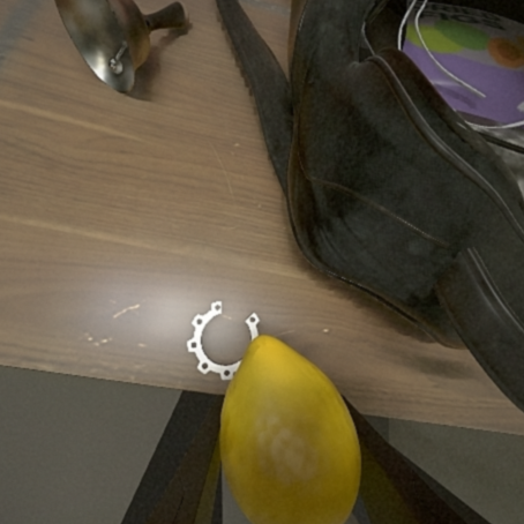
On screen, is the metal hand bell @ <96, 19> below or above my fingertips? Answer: In the shot, the metal hand bell @ <96, 19> is above the fingertips.
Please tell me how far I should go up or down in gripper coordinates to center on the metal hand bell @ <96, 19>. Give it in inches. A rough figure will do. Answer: It's 10 in up.
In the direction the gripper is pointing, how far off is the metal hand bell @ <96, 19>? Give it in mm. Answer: Around 184 mm to go.
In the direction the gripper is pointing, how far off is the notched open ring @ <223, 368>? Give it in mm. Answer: Around 47 mm to go.
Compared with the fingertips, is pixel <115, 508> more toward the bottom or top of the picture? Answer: Pixel <115, 508> is closer to the bottom edge than the fingertips.
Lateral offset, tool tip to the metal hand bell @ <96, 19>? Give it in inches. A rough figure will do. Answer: It comes to 6 in left.
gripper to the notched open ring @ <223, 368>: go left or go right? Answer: I'm going with left.
